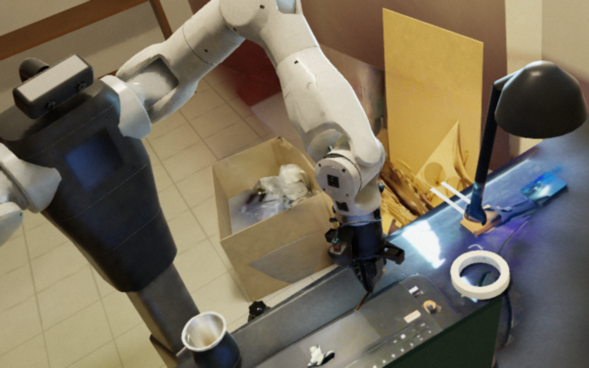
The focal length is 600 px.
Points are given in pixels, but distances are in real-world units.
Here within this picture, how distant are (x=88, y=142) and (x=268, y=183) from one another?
4.282 ft

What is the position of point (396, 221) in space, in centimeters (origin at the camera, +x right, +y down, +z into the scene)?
(36.6, 13.6, 214.9)

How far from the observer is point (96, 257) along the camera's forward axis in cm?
113.0

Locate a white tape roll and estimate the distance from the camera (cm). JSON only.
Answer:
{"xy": [485, 254], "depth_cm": 114.1}

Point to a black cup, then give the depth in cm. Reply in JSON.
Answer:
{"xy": [212, 327], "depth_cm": 111.1}

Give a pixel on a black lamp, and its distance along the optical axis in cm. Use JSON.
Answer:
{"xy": [556, 111], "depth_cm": 77.1}

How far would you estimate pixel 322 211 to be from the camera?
2.13 meters

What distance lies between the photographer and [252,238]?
208.4cm

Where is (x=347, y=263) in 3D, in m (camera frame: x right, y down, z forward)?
(0.085, 0.128, 0.968)

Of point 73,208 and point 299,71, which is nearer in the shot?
point 299,71

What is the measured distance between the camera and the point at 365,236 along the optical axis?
0.97 m

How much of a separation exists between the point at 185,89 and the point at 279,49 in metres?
0.25

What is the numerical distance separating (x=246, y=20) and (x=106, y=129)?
30.6 cm

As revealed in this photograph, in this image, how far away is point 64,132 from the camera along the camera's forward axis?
3.212 feet

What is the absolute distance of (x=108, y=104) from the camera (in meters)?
1.02

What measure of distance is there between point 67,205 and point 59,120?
5.83 inches

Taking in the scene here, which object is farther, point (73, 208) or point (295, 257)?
point (295, 257)

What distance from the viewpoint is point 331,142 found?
38.97 inches

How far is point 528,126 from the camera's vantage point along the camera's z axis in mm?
790

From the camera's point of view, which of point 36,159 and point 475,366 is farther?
point 36,159

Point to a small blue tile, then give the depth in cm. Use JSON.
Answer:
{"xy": [549, 183], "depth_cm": 125.4}
